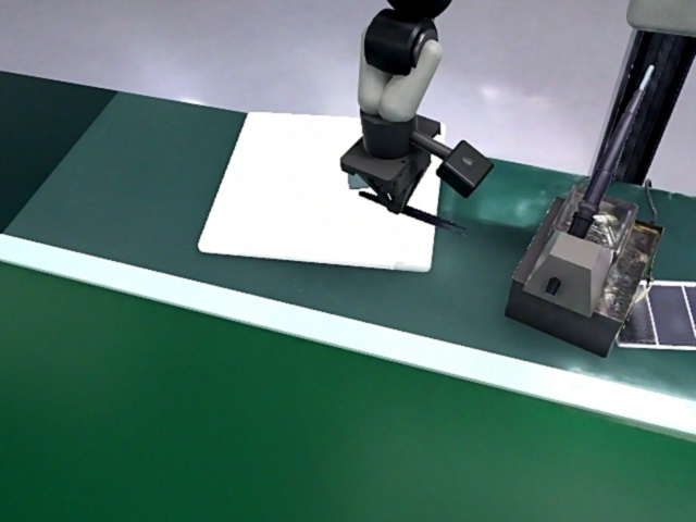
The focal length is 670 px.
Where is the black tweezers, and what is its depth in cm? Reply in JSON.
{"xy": [408, 212], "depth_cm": 75.4}
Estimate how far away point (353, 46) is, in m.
2.398
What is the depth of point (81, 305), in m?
0.827
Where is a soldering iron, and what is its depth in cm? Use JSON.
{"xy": [608, 160], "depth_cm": 67.0}
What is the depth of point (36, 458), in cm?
70.7
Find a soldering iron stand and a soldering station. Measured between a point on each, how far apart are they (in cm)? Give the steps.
Soldering iron stand: at (563, 262), depth ~ 64.8 cm
Soldering station: at (606, 330), depth ~ 69.1 cm
Gap in the image plane ~ 9.1 cm
Depth gap = 69.1 - 64.8 = 4.3 cm
Total distance = sqrt(gap in the image plane**2 + depth gap**2) = sqrt(9.1**2 + 4.3**2) = 10.1 cm
